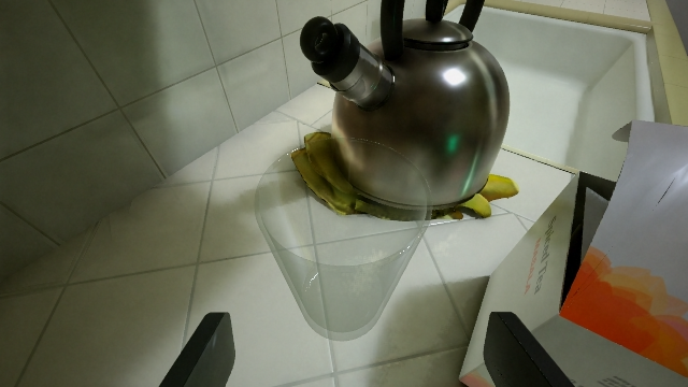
- Looking at this photo, is the clear drinking glass at (337, 192) or the kettle lid at (441, 40) farther from where the picture was taken?
- The kettle lid
- Is pixel (175, 264) nearer the camera than pixel (380, 352) is? True or false?
- False
- What is the depth value of pixel (47, 146)?
- About 23.1 cm
- Estimate the camera's range to pixel (392, 43).
- About 22.6 cm
